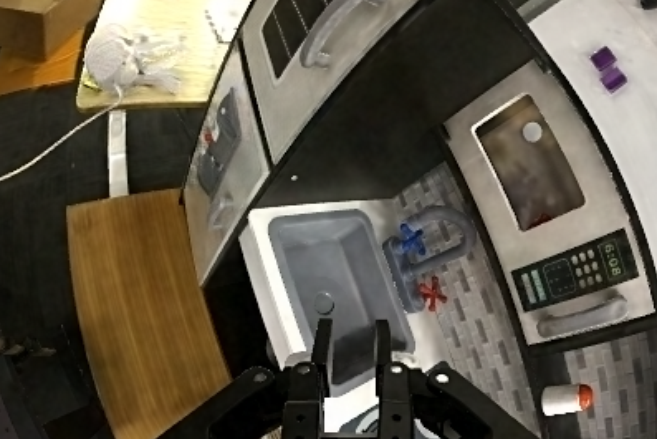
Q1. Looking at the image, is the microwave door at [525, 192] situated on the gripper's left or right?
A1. right

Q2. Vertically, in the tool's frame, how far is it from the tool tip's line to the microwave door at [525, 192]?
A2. 58 millimetres up

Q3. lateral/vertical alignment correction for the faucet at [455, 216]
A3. 124 millimetres right / 12 millimetres up

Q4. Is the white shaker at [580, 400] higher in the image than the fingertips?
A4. no

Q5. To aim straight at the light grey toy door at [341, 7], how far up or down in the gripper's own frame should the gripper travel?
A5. 207 millimetres up

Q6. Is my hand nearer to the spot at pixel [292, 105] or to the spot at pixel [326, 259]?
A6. the spot at pixel [292, 105]

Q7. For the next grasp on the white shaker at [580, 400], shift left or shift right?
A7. right

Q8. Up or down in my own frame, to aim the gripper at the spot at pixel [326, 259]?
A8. down

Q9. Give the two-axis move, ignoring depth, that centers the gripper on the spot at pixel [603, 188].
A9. 228 millimetres right / 80 millimetres up

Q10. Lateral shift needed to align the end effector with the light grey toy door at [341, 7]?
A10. 9 millimetres left

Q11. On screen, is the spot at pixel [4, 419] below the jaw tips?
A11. yes

